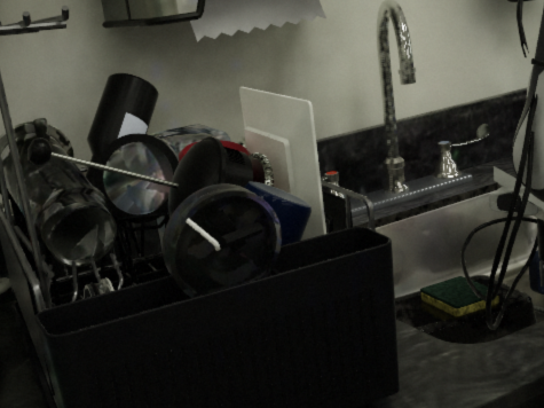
Estimate the real-world distance between the spot at pixel (x=219, y=343) and the black dish rack at pixel (x=128, y=361). Measure in m.
Answer:
Around 0.066 metres.
At what distance from the camera does the black dish rack at pixel (x=128, y=361) appear? Measure in m.
Answer:
Around 0.557 metres.
Taking depth into account, what's the distance between the spot at pixel (x=220, y=406) and the spot at pixel (x=457, y=225)? Measure in m.
Answer:
Around 0.745 metres.
Find the distance between the spot at pixel (x=405, y=365) and the spot at pixel (x=333, y=224). Measure in m.
Answer:
Around 0.144 metres.
Which sits further from the lens, the spot at pixel (x=333, y=224) or the spot at pixel (x=457, y=225)?
Answer:
The spot at pixel (x=457, y=225).
